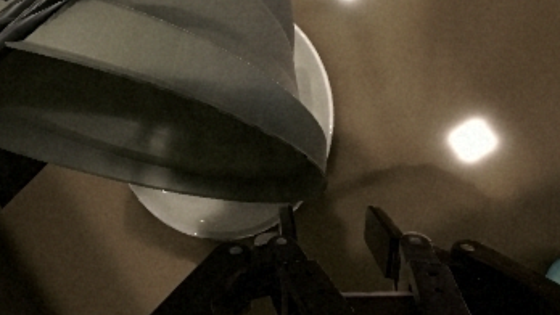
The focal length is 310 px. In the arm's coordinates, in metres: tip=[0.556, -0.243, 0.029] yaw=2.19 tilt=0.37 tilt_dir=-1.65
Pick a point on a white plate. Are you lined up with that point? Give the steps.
White plate: pixel (193, 212)
Going straight down, the gripper lands at: (339, 195)
Error right in the image: about -0.130 m
Error up in the image: about -0.018 m
Image right, in the arm's axes = (cos(yaw), sin(yaw)) = (cos(2.19), sin(2.19)) = (-0.580, 0.814)
Image up, in the arm's axes = (-sin(yaw), cos(yaw)) = (-0.814, -0.580)
Move = error right * image right + error up * image up = -0.130 * (-0.580, 0.814) + (-0.018) * (-0.814, -0.580) = (0.090, -0.095) m
Goal = tip + move = (0.556, -0.243) + (0.090, -0.095) = (0.646, -0.338) m
Distance to move = sqrt(0.090^2 + (-0.095)^2) = 0.131 m
Lined up (within 0.02 m)? 0.131 >= 0.02, so no
